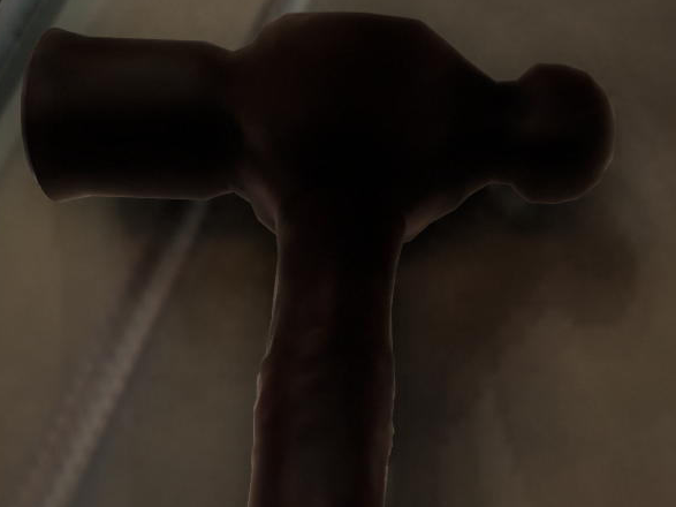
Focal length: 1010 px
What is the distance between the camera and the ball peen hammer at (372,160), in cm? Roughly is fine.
About 18 cm.
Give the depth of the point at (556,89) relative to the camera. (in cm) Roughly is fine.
About 19 cm.
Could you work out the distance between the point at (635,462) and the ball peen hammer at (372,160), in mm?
My estimate is 81 mm.
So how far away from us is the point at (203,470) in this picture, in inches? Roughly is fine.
8 in from the camera.
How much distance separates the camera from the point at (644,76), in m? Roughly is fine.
Around 0.23 m.
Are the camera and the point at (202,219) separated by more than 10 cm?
yes
